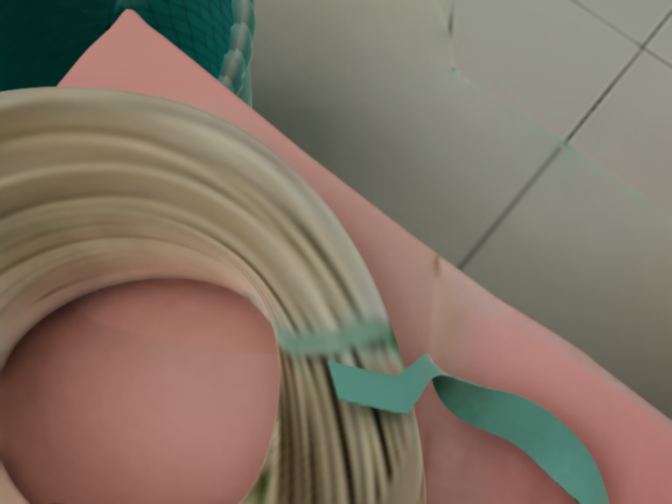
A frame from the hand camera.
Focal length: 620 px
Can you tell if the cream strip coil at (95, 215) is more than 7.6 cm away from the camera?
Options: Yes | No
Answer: Yes
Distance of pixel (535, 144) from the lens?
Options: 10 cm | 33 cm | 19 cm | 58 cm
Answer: 58 cm
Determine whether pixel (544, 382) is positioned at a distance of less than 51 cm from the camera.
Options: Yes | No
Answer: Yes
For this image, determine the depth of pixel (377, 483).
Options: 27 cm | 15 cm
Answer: 15 cm
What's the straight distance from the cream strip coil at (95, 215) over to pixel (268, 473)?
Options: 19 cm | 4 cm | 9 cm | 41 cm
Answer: 9 cm
